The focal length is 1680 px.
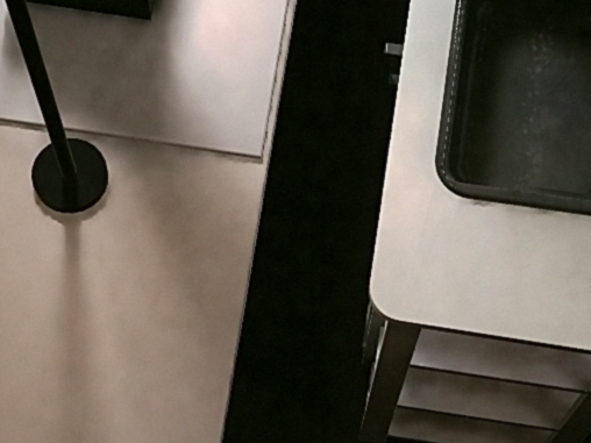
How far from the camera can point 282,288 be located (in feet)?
6.488

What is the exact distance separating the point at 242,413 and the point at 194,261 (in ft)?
1.429

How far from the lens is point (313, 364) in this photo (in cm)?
194.8

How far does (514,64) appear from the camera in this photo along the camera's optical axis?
153.3 cm

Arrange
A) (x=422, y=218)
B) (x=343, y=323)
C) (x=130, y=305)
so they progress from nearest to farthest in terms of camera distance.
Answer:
(x=422, y=218) → (x=130, y=305) → (x=343, y=323)

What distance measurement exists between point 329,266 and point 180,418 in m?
0.534

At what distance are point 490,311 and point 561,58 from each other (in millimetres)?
276

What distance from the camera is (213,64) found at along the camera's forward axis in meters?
1.592

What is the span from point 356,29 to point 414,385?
0.540 meters

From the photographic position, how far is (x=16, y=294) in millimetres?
1521

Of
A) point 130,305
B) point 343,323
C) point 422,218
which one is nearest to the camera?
point 422,218

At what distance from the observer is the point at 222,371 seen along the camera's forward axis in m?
1.501

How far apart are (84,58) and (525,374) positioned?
51.0 centimetres

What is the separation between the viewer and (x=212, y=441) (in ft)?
4.857

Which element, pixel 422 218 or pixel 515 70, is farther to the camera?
pixel 515 70

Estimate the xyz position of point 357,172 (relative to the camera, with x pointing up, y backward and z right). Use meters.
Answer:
(0.059, -2.027, 0.075)

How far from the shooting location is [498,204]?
1.425m

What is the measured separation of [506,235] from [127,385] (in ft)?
1.186

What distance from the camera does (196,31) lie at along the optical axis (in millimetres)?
1603

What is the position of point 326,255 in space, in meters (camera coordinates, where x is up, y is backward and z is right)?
(-0.040, -1.992, 0.036)

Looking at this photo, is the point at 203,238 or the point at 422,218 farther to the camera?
the point at 203,238

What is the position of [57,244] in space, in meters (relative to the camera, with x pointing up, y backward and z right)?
(-0.021, -1.538, -0.217)

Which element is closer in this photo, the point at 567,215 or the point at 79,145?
the point at 567,215
